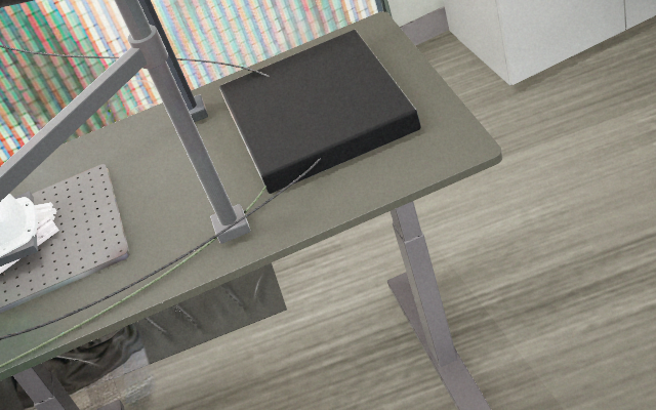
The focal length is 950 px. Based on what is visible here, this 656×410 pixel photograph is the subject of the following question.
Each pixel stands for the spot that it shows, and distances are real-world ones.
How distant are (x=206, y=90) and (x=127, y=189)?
0.320 metres

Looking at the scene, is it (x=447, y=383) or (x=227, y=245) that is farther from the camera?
(x=447, y=383)

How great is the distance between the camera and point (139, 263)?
5.764 feet

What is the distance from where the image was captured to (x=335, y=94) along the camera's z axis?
1.896 metres

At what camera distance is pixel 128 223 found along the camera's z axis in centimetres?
184.9

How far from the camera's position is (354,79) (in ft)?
6.293

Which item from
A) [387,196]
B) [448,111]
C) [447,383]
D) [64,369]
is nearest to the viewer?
[387,196]

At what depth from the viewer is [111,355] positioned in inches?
112.38

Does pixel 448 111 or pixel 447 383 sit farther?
pixel 447 383

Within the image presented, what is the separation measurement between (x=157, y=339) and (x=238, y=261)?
1216 millimetres

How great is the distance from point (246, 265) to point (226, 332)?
3.798ft

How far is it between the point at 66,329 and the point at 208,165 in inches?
15.27

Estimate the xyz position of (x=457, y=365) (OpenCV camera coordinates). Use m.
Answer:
(0.333, 0.412, 2.450)

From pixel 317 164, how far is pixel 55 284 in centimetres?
53.1

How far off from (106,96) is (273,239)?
1.421 ft

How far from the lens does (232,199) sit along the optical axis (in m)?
1.823

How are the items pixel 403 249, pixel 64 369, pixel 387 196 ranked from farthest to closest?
pixel 64 369
pixel 403 249
pixel 387 196

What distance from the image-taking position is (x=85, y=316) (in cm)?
169.3

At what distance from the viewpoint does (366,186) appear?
5.751 ft

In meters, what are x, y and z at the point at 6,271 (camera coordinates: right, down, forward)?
(-0.612, 0.126, 1.818)

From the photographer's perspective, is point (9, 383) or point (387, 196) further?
point (9, 383)

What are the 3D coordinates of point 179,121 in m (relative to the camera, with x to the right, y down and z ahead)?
(-0.242, -0.137, 1.562)

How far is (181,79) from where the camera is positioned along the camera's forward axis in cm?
197.6
